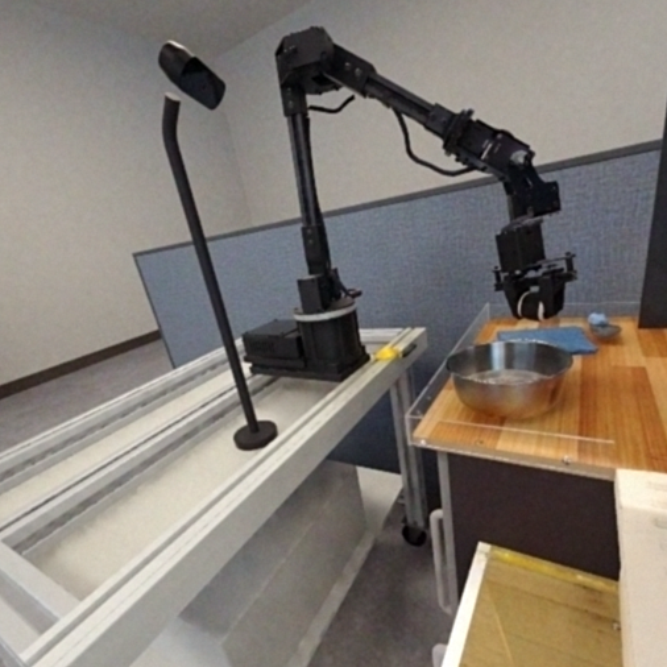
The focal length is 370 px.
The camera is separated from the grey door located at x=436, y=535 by 16.9 inches.
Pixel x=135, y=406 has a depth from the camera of 25.3 inches.
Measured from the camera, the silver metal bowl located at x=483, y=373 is 17.4 inches away.
